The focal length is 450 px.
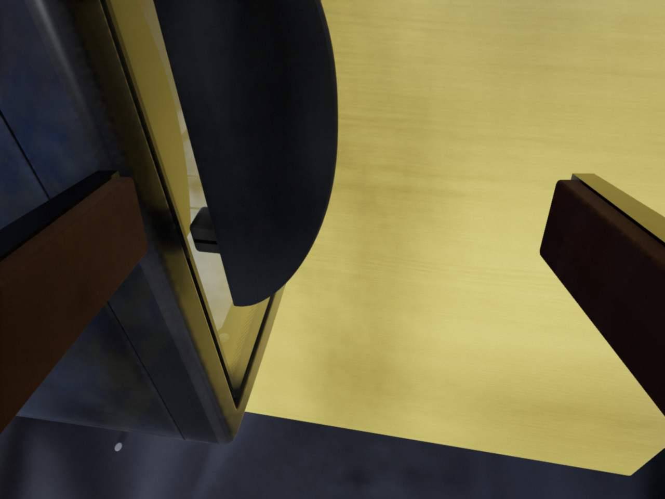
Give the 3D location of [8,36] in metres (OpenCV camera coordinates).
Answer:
(-0.057, -0.037, 0.078)

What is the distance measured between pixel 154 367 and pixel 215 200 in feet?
0.236

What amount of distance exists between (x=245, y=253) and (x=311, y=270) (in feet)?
0.880

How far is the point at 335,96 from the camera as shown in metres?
0.111

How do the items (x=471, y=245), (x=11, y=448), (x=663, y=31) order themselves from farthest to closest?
(x=11, y=448)
(x=471, y=245)
(x=663, y=31)

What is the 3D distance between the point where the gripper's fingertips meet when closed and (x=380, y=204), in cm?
25.5

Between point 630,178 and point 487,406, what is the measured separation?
1.017 feet

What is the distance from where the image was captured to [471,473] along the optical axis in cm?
104.0

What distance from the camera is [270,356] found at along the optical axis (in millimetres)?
507

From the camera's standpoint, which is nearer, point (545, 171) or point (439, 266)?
point (545, 171)

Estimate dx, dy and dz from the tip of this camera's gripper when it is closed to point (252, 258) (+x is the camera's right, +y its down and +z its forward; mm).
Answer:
(-25, 9, 48)

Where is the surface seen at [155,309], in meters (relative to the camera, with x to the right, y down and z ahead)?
(-0.051, 0.017, 0.129)

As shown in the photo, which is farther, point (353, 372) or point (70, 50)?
point (353, 372)

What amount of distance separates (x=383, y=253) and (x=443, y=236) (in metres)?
0.051

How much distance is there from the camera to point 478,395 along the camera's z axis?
1.607ft

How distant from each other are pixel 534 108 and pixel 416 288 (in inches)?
6.96

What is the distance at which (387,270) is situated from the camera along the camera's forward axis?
1.249 feet

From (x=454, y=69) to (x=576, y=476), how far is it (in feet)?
3.662

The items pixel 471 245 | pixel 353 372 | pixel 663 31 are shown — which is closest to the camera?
pixel 663 31

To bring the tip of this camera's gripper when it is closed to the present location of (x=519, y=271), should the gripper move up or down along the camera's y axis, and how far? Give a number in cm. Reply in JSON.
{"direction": "down", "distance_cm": 2.3}

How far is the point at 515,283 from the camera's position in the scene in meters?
0.365

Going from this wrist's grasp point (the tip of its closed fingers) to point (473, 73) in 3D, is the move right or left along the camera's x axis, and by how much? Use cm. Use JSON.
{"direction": "right", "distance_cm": 7.9}

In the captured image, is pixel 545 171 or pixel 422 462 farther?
pixel 422 462

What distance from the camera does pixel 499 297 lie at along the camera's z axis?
380 millimetres

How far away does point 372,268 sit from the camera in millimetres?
383

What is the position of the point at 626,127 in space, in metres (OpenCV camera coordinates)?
(0.174, -0.072, 0.265)

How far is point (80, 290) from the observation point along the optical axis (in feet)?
0.211
